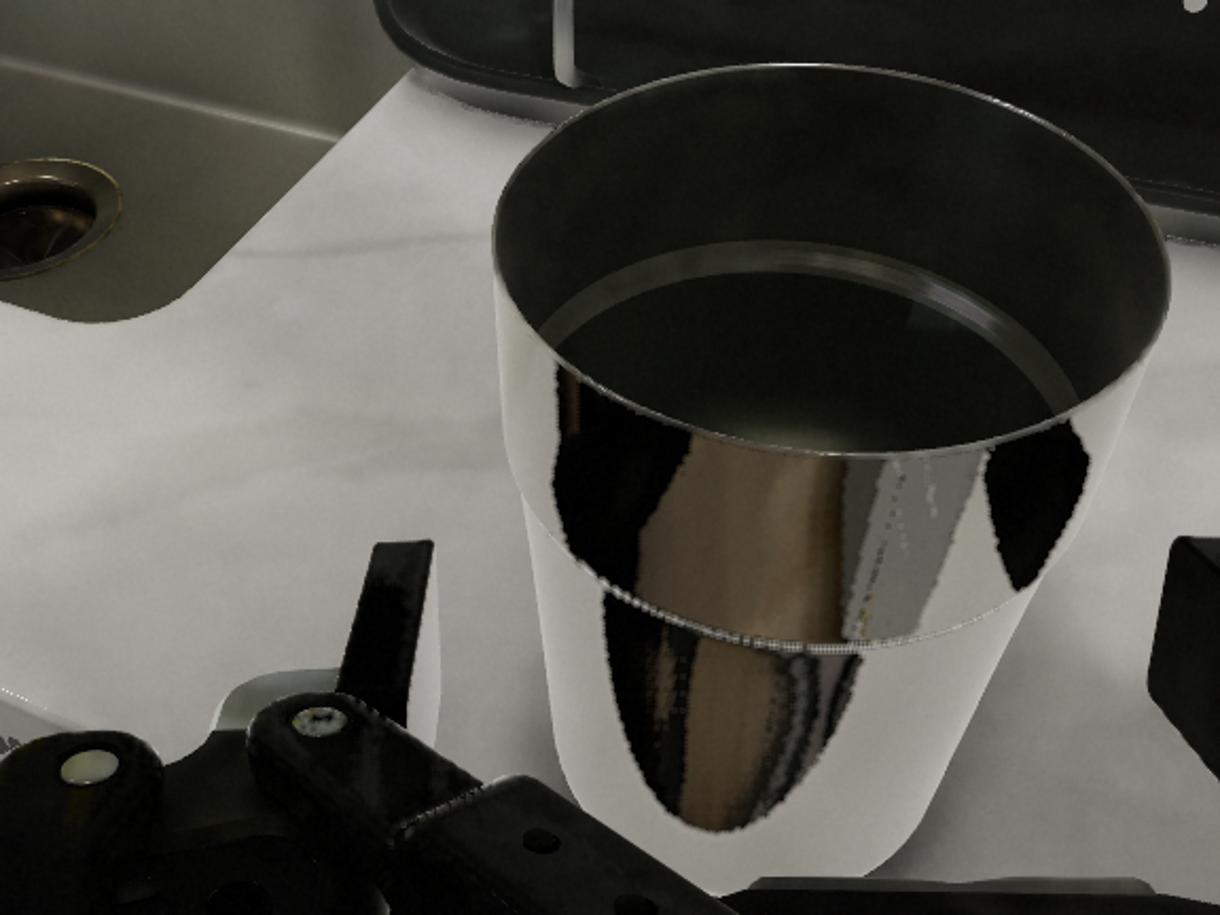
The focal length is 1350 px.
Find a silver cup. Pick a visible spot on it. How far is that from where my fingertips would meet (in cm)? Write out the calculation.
Where the fingertips would meet: pixel (770, 569), depth ≈ 17.3 cm
Silver cup: pixel (778, 600), depth ≈ 13.2 cm
Forward = object depth − fingertip depth = 13.2 − 17.3 = -4.1 cm
Right of the fingertips ≈ -0.8 cm
Down from the fingertips ≈ 0.0 cm
Total distance = √(forward² + right² + down²) = √((-4.1)² + (-0.8)² + 0.0²) = 4.2 cm
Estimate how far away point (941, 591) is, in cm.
13.2
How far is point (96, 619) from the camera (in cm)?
23.5
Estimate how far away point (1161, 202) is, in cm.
28.1
